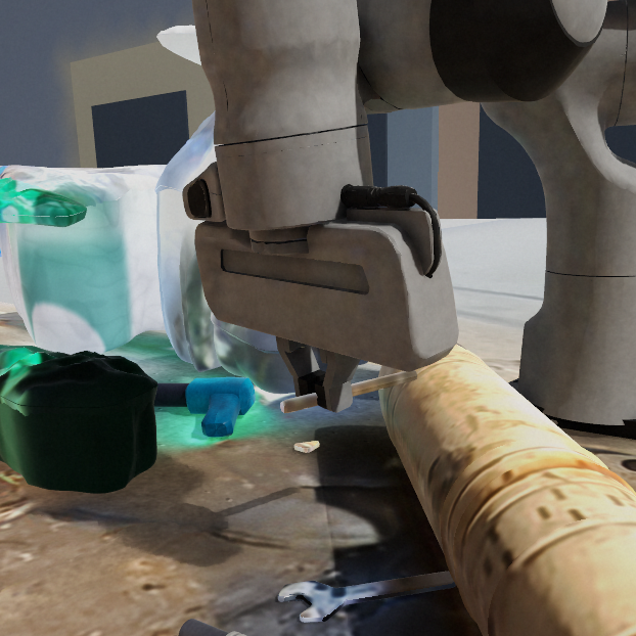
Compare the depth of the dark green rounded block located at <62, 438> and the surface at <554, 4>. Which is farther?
dark green rounded block located at <62, 438>
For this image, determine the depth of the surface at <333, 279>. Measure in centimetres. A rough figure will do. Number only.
37
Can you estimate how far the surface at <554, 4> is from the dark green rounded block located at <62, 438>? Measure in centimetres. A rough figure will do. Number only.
46
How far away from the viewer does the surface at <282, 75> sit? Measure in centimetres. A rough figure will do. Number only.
34
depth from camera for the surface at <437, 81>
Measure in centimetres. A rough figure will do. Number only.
38
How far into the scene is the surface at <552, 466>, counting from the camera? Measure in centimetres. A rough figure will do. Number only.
34
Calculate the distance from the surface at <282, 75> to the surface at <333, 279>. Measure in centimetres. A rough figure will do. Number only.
11
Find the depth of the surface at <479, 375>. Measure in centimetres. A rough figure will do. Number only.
50
